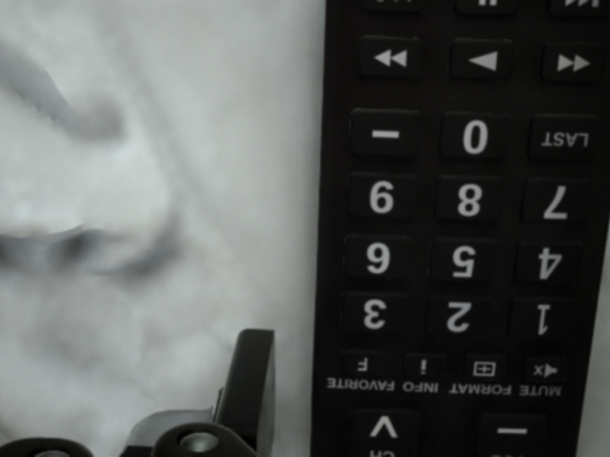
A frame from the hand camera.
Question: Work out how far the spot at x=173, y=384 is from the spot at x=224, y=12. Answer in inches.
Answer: approx. 2.8 inches

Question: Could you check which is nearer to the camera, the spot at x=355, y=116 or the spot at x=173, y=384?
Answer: the spot at x=355, y=116

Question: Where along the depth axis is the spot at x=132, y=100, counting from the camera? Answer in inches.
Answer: approx. 6.2 inches

